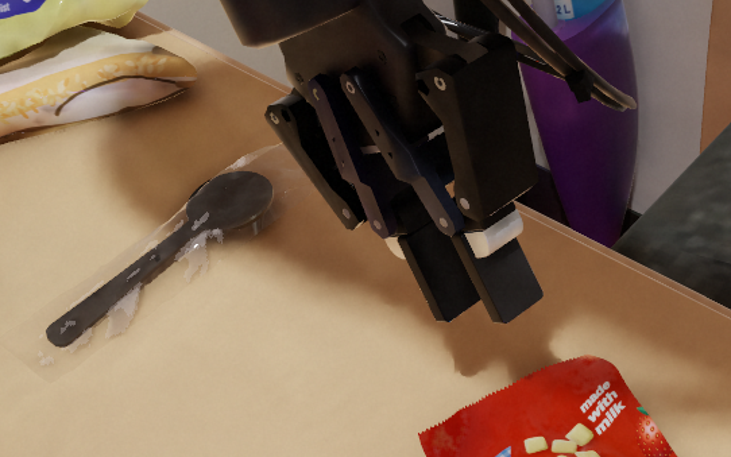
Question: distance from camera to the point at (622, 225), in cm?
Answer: Close to 172.4 cm.

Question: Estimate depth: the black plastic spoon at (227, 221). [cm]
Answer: Looks like 72.3 cm.

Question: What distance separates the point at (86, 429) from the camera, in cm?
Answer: Roughly 65.0 cm from the viewpoint.

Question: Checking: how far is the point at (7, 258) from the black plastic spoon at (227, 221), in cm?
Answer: approx 10.8 cm

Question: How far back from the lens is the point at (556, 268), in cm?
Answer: About 69.5 cm.

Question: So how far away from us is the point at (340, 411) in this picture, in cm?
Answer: It's about 64.4 cm away.

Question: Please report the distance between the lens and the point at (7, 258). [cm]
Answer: About 73.5 cm.

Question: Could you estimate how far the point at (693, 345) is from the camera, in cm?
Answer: Roughly 65.3 cm.

